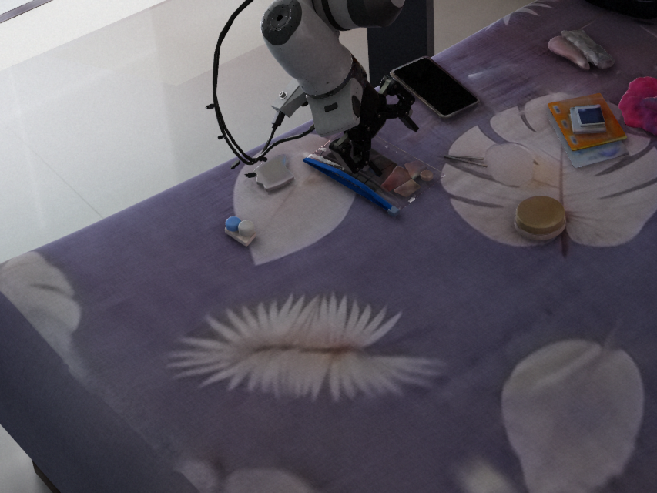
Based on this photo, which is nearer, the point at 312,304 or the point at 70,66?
the point at 312,304

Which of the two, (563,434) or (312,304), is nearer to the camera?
(563,434)

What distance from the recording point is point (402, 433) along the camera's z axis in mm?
2540

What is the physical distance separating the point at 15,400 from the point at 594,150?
38.57 inches

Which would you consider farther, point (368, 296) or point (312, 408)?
point (368, 296)

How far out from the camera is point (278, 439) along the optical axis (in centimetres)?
253.4

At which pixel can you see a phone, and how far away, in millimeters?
(444, 93), 3082 millimeters

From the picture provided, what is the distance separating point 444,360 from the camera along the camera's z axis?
104.07 inches

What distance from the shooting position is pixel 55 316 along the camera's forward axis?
2740 mm

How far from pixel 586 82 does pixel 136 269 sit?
2.704 feet

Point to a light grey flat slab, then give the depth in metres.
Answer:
(268, 179), 2.945 metres

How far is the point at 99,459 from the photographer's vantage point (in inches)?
102.02

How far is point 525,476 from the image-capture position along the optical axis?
2476mm

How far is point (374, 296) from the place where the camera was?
9.022 feet

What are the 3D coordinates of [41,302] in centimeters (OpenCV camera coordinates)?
(-42.2, 8.2, 276.3)

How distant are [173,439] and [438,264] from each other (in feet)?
1.665

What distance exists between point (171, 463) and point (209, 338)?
24.0cm

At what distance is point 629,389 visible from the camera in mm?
2584

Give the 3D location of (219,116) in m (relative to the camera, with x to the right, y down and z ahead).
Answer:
(-0.157, -0.187, 2.717)
